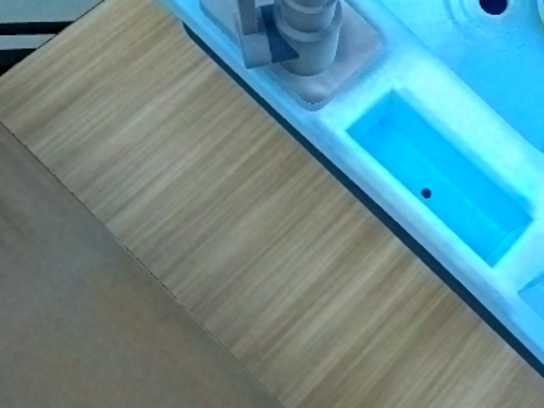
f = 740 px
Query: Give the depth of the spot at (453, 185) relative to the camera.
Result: It's roughly 37.2 cm from the lens.
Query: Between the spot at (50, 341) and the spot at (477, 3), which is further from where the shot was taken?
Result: The farther one is the spot at (477, 3).
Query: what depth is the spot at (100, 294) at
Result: 31.6 cm or so.
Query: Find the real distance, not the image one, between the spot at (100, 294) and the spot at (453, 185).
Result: ~17.2 cm
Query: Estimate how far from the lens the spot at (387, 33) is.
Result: The camera is 35.1 cm from the spot at (387, 33).
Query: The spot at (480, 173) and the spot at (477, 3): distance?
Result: Roughly 13.5 cm.
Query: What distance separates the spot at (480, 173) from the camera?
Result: The camera is 33.9 cm from the spot at (480, 173).
